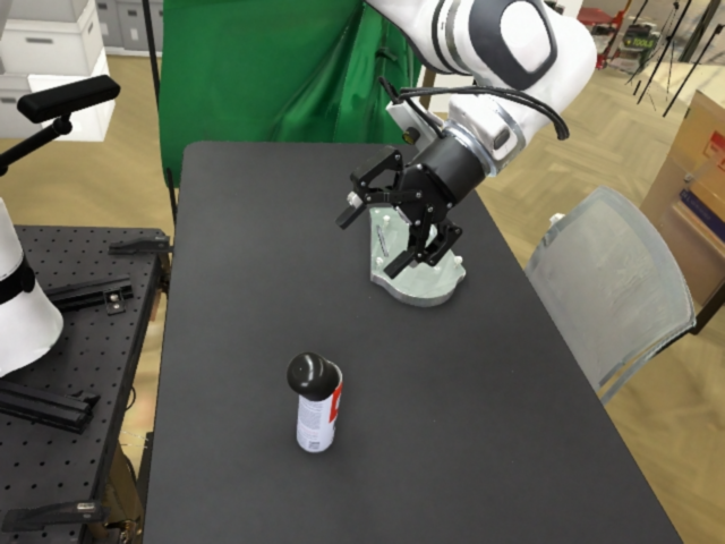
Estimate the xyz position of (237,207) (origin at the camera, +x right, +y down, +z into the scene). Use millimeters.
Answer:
(-265, -136, 1133)

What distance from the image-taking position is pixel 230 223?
3.580ft

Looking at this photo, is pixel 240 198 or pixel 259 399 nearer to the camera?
pixel 259 399

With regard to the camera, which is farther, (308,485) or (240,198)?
(240,198)

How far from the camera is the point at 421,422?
80.1cm

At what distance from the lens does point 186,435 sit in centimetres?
73.9

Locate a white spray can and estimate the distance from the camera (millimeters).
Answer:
(321, 419), 687 millimeters

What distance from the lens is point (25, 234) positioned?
99.8 cm

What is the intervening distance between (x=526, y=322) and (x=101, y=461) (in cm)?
72.1

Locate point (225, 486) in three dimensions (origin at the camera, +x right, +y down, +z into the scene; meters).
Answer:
(-0.177, 0.279, 0.694)

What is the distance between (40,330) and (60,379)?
82 mm

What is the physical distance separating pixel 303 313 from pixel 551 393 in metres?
0.435

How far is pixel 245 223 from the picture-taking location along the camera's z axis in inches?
43.19

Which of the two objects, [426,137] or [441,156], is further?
[426,137]

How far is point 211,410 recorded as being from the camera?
77.2 centimetres

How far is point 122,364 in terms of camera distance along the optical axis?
807 millimetres

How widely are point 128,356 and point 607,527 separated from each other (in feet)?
2.388

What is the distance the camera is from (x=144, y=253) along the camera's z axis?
99.6 cm
